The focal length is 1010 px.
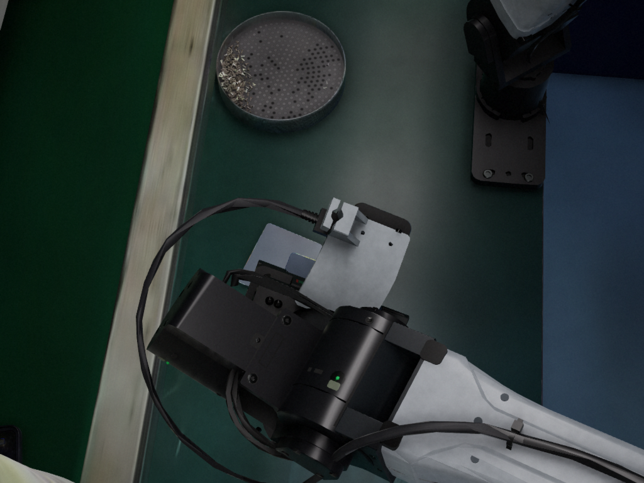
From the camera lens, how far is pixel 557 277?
182.1 centimetres

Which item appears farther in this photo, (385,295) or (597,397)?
(597,397)

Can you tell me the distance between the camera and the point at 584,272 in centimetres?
182.5

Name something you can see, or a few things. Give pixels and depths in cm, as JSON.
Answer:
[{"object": "round metal screw tray", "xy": [287, 37], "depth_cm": 103.4}]

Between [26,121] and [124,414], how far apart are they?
0.33 m

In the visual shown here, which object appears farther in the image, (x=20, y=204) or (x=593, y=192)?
(x=593, y=192)

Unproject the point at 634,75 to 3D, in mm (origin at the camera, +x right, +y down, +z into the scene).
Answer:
(610, -323, 1976)

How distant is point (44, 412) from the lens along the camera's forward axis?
896mm

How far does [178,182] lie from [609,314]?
1.06 metres

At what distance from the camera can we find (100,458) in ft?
2.85

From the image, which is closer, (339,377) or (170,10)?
(339,377)

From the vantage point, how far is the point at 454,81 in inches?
40.36

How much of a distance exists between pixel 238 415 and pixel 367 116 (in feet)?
1.68

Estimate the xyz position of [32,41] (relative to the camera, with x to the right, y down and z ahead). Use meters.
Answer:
(-0.302, -0.208, 1.055)

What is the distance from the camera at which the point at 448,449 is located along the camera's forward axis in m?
0.48

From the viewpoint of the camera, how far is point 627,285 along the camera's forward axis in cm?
181.4

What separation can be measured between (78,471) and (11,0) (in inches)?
20.12

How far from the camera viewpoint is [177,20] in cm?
105.1
